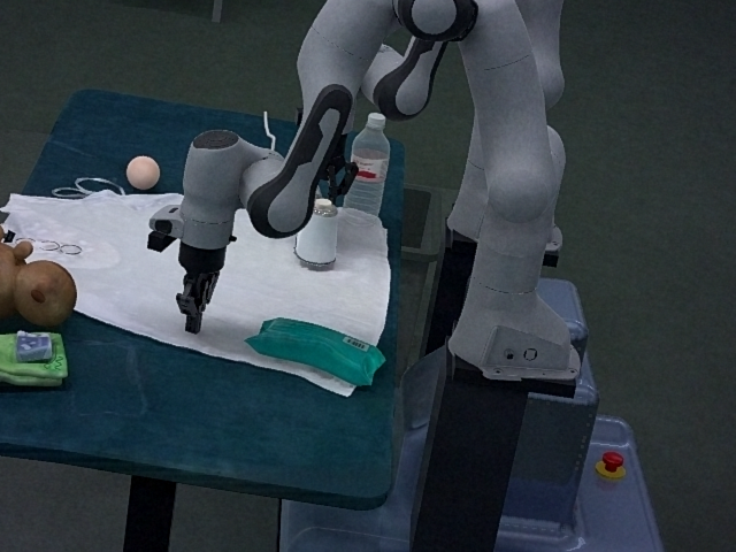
Prompt: Relative to the camera, is the teal wet wipes pack at (x=283, y=337) farther off than the light pink ball at (x=143, y=169)?
Response: No.

Prompt: In this picture, how far from the camera is the clear water bottle at (x=373, y=150)?
Response: Around 3.4 m.

Prompt: Can you tell how far the surface at (x=539, y=69) is from the camera?
Response: Around 3.3 m.

Prompt: How far off is the surface at (x=538, y=163) from whoever took this picture?
Response: Around 2.9 m.

Prompt: The surface at (x=483, y=453) is how far from the camera?
Response: Around 3.1 m.

Prompt: Estimate depth: the surface at (x=15, y=255).
Response: Around 2.9 m.

